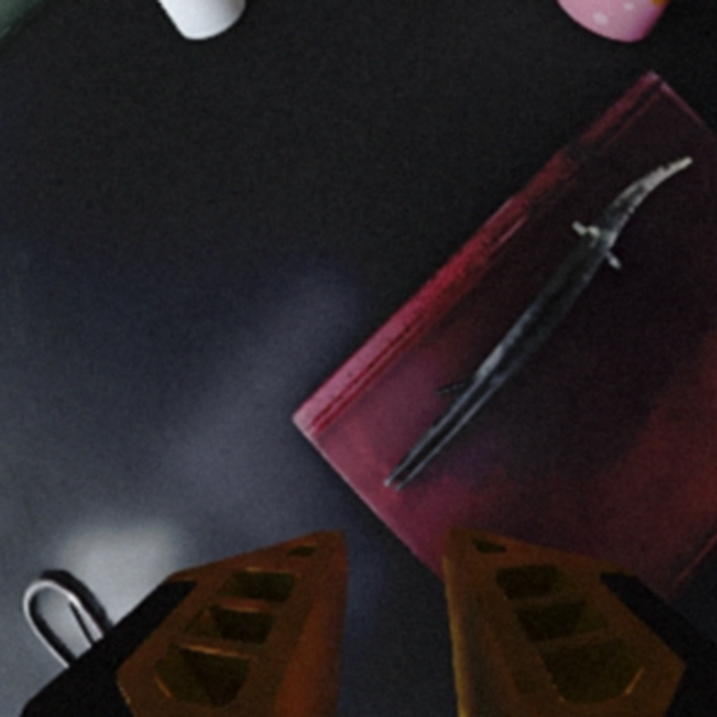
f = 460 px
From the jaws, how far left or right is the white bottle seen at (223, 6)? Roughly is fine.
7 centimetres left
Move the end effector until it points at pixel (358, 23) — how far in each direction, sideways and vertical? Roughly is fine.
1 centimetre left and 14 centimetres up
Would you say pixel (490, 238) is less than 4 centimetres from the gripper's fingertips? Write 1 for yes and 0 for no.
0
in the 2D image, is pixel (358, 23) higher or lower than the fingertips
higher
